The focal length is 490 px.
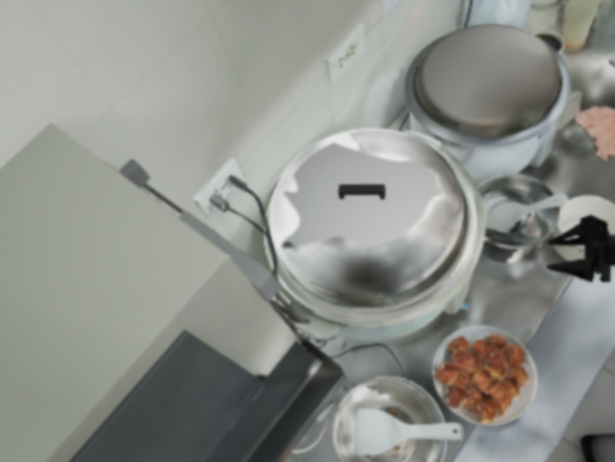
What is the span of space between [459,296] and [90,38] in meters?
0.806

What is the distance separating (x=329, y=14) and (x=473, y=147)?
0.431 m

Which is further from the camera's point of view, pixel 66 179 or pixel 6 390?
pixel 66 179

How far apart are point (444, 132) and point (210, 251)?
768 millimetres

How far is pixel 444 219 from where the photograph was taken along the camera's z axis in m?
0.917

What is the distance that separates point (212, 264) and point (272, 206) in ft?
1.754

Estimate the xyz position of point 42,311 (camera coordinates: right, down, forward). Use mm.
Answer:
(-267, 82, 498)

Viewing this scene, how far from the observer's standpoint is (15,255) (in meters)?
0.538

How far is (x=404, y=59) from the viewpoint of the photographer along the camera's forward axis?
1.275m

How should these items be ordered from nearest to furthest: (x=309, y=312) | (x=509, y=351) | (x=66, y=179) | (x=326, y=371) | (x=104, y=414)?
(x=104, y=414) → (x=66, y=179) → (x=326, y=371) → (x=309, y=312) → (x=509, y=351)

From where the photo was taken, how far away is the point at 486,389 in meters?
0.968

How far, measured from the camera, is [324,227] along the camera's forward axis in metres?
0.953

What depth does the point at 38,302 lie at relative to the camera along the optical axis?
50.4 centimetres

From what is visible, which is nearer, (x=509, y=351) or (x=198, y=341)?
(x=198, y=341)

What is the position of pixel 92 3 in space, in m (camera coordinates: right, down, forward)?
(-0.255, -0.269, 0.597)

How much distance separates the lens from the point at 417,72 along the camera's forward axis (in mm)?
1162

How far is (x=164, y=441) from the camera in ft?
1.867
